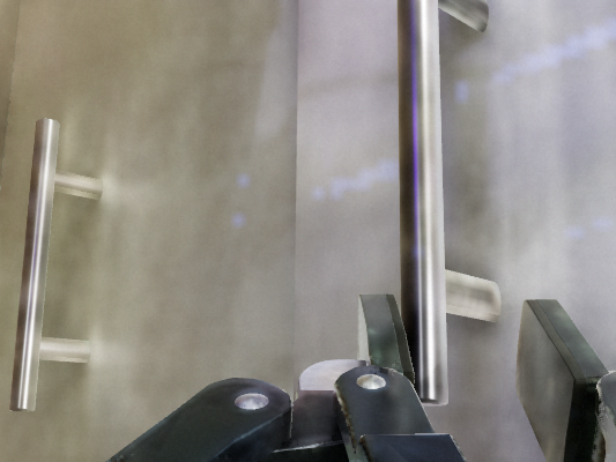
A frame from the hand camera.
camera proximity point (73, 308) vs point (366, 415): point (366, 415)
camera depth of point (105, 109) (cm): 40.8
point (276, 42) distance to camera (cm): 29.8
point (534, 392) distance from viewpoint (cm): 15.6
